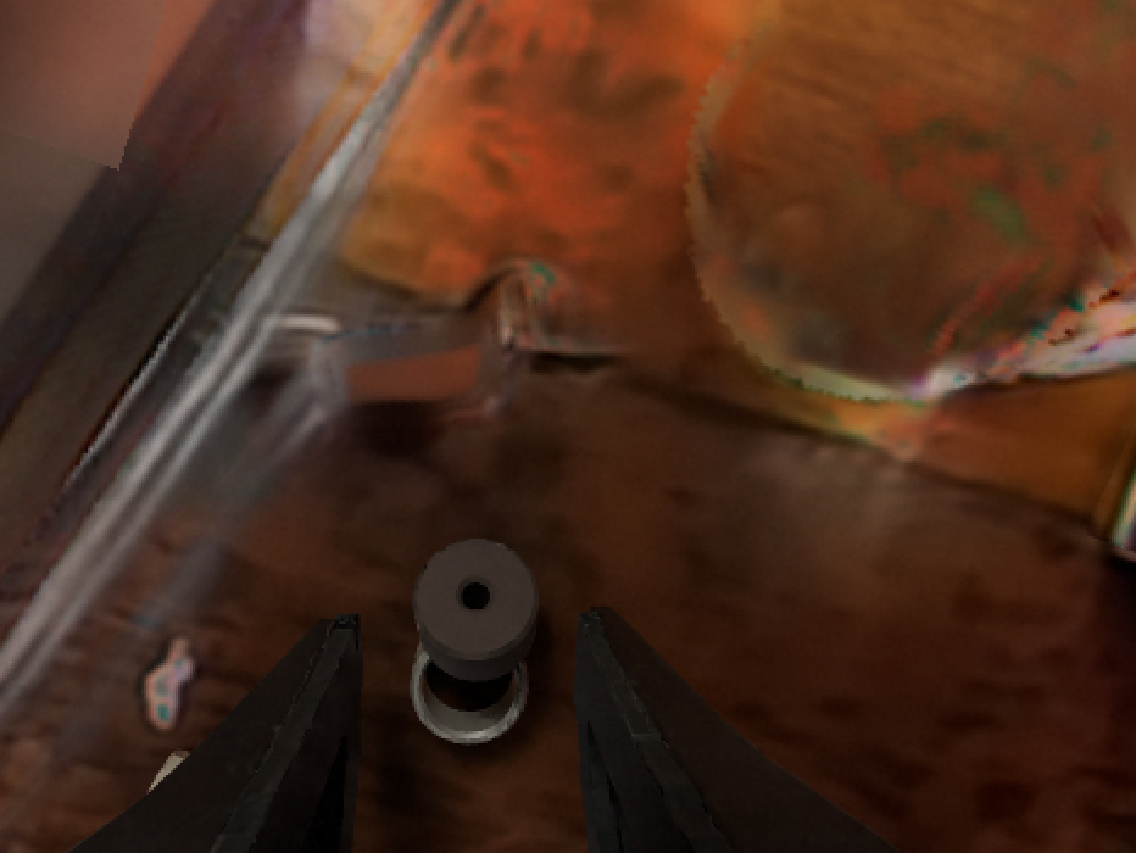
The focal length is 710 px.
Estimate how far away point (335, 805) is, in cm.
7.9
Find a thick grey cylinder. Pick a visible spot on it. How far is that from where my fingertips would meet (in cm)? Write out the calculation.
Where the fingertips would meet: pixel (467, 651), depth ≈ 9.4 cm
Thick grey cylinder: pixel (444, 591), depth ≈ 9.9 cm
Ahead = object depth − fingertip depth = 9.9 − 9.4 = 0.5 cm
Right of the fingertips ≈ -0.3 cm
Down from the fingertips ≈ -0.6 cm
Total distance = √(ahead² + right² + down²) = √(0.5² + (-0.3)² + (-0.6)²) = 0.8 cm
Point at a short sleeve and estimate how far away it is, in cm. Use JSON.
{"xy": [427, 710], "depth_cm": 10.5}
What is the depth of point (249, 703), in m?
0.07
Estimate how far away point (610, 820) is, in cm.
7.9
